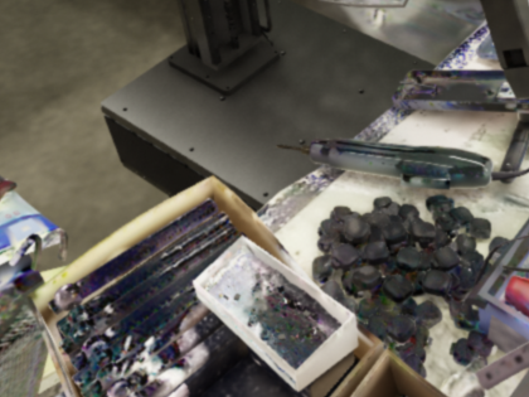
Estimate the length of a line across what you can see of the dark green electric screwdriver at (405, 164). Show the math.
Actual size ~ 22.8 cm
Opposite edges: (309, 157), (491, 172)
Size in the image = sqrt((491 - 309)**2 + (172 - 157)**2) = 183 px
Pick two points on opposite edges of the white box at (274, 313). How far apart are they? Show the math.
Actual size ~ 8.2 cm
Opposite edges: (246, 344), (307, 280)
Size in the image = sqrt((307 - 246)**2 + (344 - 280)**2) = 88 px
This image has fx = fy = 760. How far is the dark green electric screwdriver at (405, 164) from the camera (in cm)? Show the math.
Depth = focal length * actual size / size in the image = 760 * 22.8 / 183 = 94.7 cm
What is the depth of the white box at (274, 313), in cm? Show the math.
Depth = focal length * actual size / size in the image = 760 * 8.2 / 88 = 70.8 cm
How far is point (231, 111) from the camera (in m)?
1.56
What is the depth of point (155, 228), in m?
0.84
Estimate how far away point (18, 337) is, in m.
0.93
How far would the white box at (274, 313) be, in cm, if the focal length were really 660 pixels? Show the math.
Depth = focal length * actual size / size in the image = 660 * 8.2 / 88 = 61.5 cm
